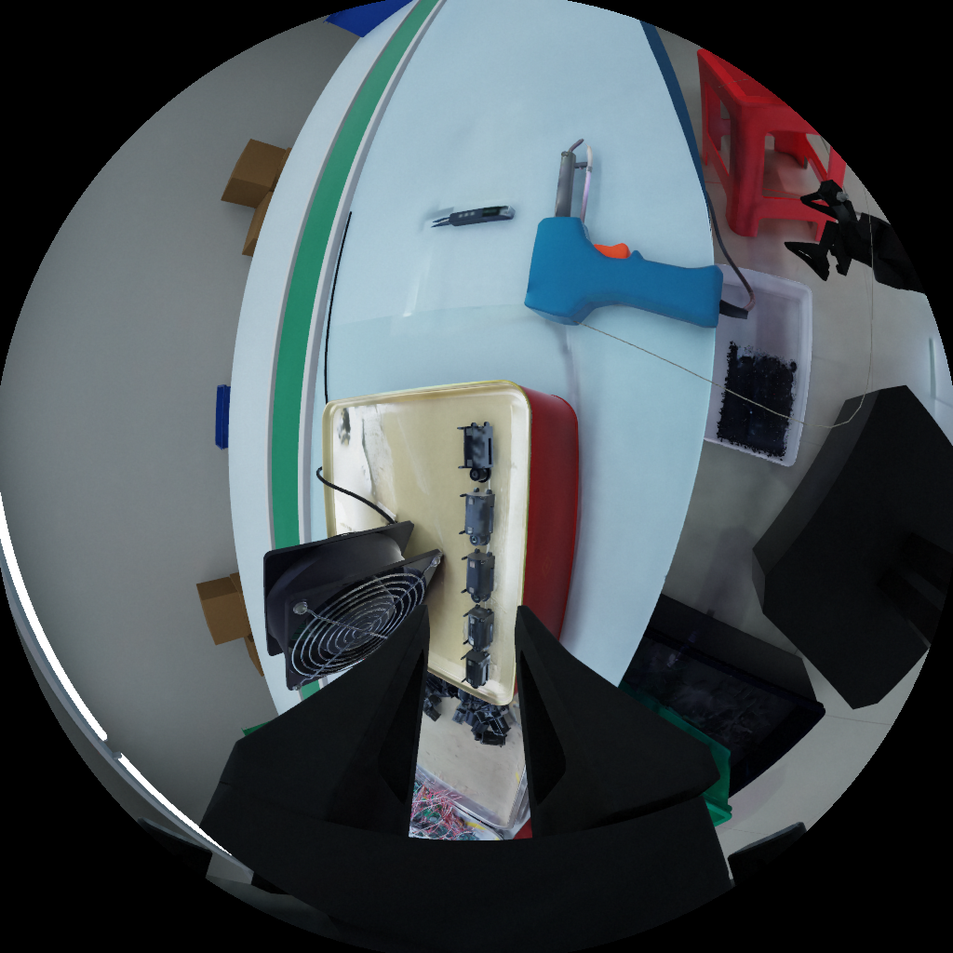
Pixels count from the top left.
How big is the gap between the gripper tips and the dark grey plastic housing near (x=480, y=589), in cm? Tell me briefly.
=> Close to 10.4 centimetres.
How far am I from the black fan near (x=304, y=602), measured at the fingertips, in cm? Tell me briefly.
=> Roughly 10.2 centimetres.
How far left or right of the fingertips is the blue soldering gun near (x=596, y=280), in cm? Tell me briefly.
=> Should be 8.1 centimetres right.
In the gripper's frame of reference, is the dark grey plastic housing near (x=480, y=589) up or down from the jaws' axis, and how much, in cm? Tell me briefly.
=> It's 6.0 centimetres down.
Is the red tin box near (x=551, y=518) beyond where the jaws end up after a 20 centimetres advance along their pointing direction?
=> no
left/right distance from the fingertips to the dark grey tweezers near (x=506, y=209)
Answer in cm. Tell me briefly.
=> Should be 2.9 centimetres right.
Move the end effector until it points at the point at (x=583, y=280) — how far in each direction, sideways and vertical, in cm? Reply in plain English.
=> 7.4 centimetres right and 13.5 centimetres up in the end effector's frame.
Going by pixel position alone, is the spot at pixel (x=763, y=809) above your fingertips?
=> No.
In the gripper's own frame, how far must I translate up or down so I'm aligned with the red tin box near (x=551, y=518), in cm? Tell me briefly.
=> Move the gripper 2.0 centimetres down.
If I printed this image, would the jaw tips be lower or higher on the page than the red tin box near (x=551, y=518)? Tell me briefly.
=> The jaw tips are lower in the image.
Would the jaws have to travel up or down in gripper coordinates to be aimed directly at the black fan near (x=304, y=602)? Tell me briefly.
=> Shift down.
